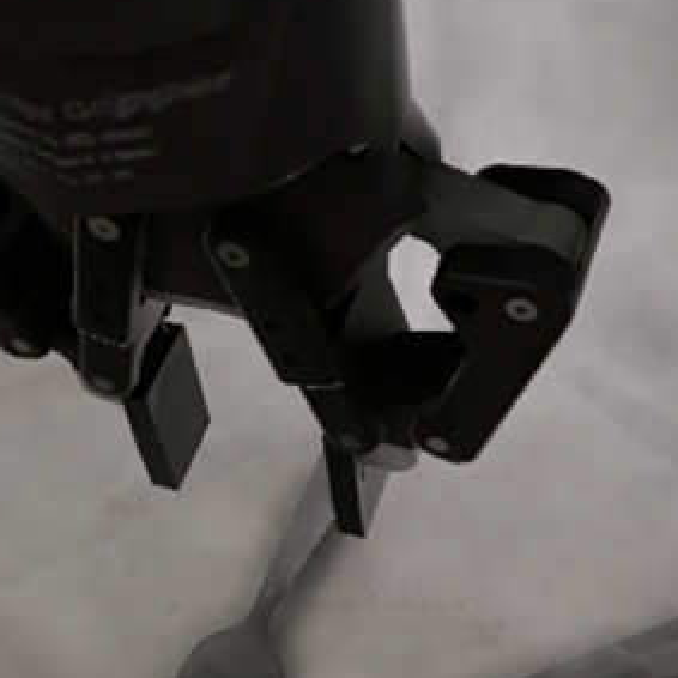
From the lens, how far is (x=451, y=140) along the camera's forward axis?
48.7 centimetres

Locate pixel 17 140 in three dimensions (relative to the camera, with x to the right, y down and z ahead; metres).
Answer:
(-0.047, -0.029, 0.207)

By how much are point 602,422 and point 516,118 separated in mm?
105

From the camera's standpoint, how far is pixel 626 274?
46.6 centimetres

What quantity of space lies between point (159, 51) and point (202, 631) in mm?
225

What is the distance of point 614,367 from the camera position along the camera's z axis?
0.46 meters

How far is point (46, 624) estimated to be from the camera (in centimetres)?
38.0

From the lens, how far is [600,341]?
0.47 m

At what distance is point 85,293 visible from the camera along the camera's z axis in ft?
0.86

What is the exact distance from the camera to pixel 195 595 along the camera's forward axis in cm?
39.1

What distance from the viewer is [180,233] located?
0.25 metres

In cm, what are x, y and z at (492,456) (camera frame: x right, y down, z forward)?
(4.6, 3.6, 44.0)

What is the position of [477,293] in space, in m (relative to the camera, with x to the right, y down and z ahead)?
(0.022, -0.007, 0.232)

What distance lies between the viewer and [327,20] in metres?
0.20
